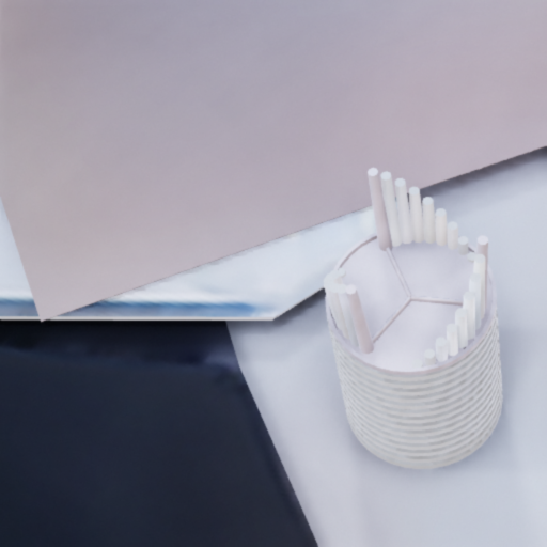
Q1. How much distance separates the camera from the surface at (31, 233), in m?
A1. 0.624

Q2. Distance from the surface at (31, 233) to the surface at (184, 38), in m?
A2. 0.082

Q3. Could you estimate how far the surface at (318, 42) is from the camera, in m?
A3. 0.649

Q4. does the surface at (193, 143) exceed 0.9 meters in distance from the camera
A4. No

